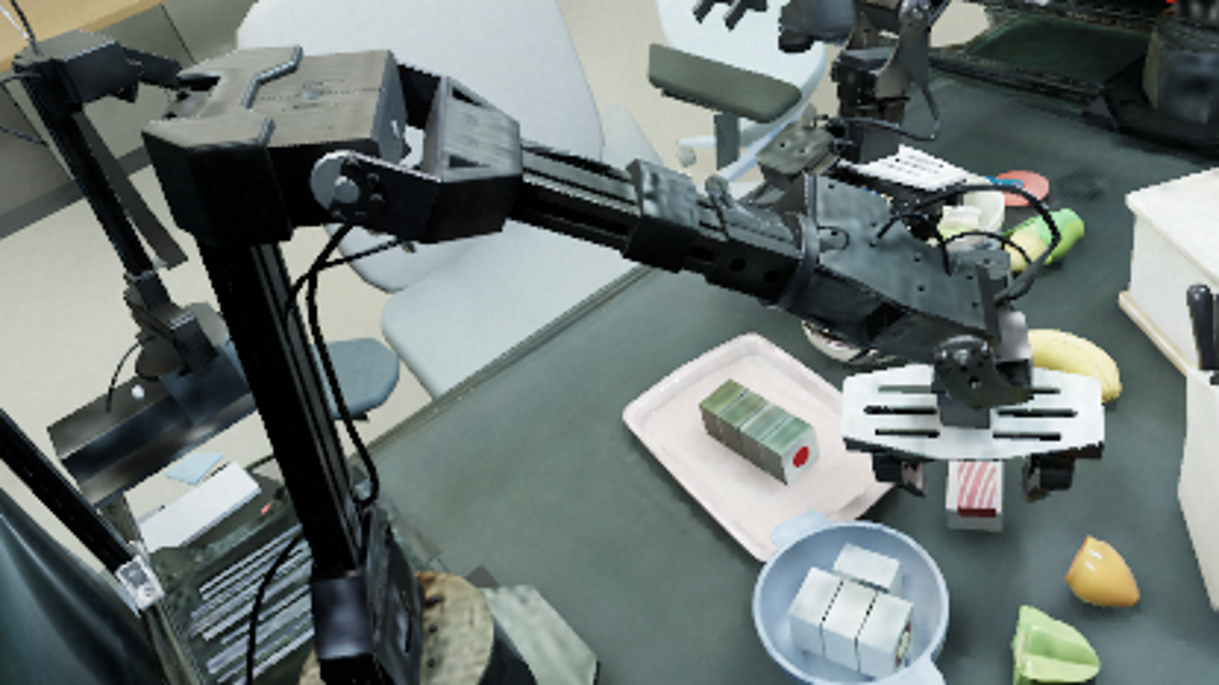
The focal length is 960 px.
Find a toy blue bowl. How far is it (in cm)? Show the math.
Pixel: (800, 548)
Edge pixels: (755, 585), (945, 638)
Size in pixels = sqrt((945 - 755)^2 + (638 - 585)^2) = 197 px
Real size: about 12.1 cm
Distance from the camera = focal length * real size / size in pixels = 960 * 12.1 / 197 = 59.0 cm
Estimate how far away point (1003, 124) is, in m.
1.066
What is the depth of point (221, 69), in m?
0.389
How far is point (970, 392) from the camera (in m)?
0.506
